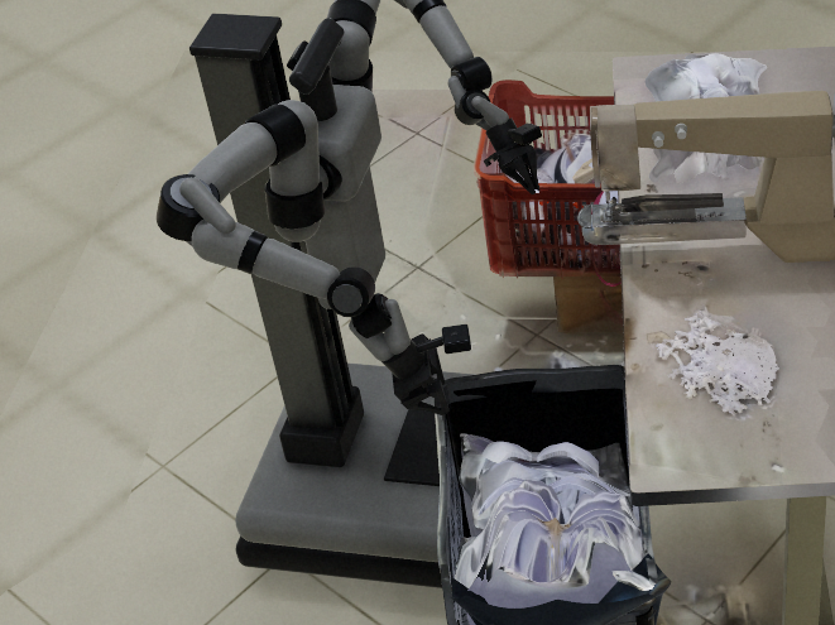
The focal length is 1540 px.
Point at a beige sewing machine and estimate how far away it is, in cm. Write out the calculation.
Pixel: (792, 206)
Edges: (594, 175), (832, 175)
Apparent span = 832 - 594 = 238 px
Physical span ~ 42.2 cm
Depth = focal length * physical span / apparent span = 1540 * 42.2 / 238 = 273.1 cm
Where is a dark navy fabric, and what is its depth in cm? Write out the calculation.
Pixel: (569, 621)
Edges: (470, 616), (660, 604)
Apparent span = sqrt((660 - 470)**2 + (616 - 604)**2) = 190 px
Physical span ~ 29.4 cm
Depth = focal length * physical span / apparent span = 1540 * 29.4 / 190 = 238.3 cm
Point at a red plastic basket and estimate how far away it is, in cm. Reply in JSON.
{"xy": [493, 193], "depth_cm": 336.5}
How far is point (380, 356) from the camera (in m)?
2.378
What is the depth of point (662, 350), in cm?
267.5
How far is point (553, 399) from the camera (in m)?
2.801
